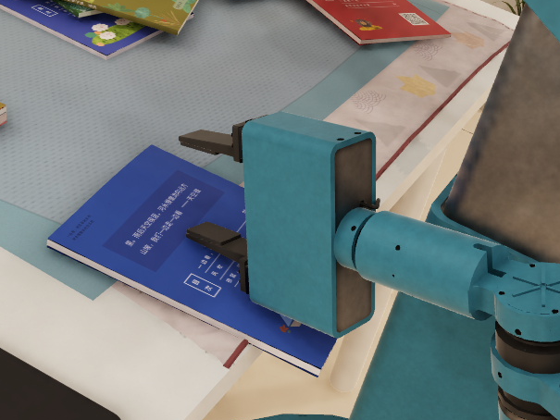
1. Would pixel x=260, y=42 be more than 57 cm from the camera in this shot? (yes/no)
Yes
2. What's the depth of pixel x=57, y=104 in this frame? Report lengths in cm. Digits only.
89
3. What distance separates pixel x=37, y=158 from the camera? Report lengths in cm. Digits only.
81
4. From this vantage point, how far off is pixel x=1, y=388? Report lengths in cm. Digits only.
59
